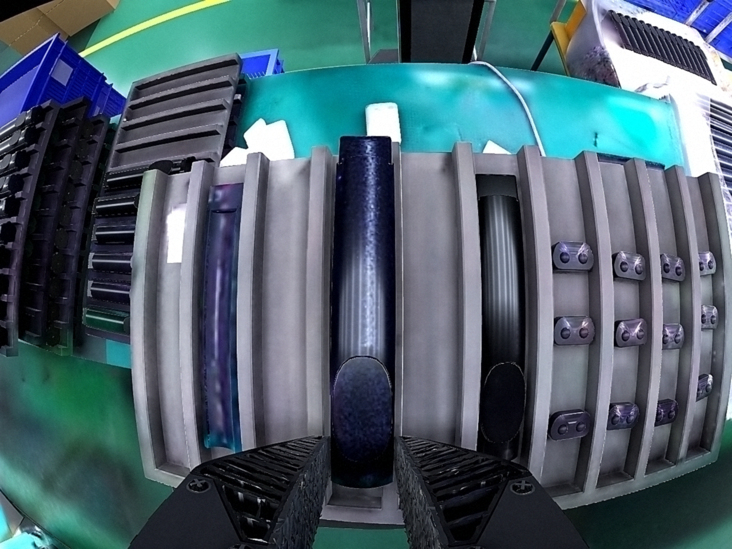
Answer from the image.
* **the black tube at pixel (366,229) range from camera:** 4.6 in
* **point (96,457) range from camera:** 14.0 in
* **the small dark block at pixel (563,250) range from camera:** 5.3 in
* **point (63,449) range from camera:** 14.3 in
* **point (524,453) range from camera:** 5.2 in
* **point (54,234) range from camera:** 12.4 in
